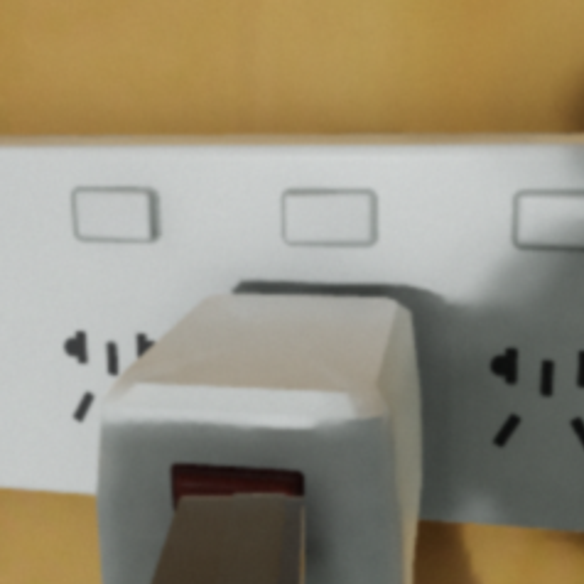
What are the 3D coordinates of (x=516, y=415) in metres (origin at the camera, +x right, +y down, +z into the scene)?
(0.041, 0.023, 0.150)

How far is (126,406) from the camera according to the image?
103 millimetres

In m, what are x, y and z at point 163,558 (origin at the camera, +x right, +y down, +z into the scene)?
(-0.011, 0.022, 0.071)

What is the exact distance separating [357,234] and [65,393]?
0.069m

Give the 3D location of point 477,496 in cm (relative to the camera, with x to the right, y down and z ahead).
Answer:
(3.5, 3.8, 15.6)

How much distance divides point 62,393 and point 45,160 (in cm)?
4.7

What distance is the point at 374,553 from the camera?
10.0 cm

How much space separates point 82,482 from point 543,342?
0.318ft

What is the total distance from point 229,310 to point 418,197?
0.039 metres

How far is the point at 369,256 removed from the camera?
14.8cm

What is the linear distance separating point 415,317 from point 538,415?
29 millimetres

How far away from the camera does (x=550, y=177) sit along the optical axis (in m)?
0.138

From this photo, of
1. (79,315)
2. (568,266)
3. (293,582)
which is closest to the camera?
(293,582)

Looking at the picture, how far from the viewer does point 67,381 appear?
167 mm

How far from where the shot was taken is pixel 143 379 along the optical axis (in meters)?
0.105

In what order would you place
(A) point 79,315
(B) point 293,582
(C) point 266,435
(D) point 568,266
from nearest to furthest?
1. (B) point 293,582
2. (C) point 266,435
3. (D) point 568,266
4. (A) point 79,315

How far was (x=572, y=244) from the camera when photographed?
0.454ft

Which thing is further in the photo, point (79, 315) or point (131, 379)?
point (79, 315)

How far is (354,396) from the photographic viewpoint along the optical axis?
3.87 inches

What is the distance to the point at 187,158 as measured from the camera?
15.0cm

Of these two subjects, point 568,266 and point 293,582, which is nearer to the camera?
point 293,582

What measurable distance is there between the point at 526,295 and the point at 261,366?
0.193 ft

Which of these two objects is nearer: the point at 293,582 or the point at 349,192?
the point at 293,582
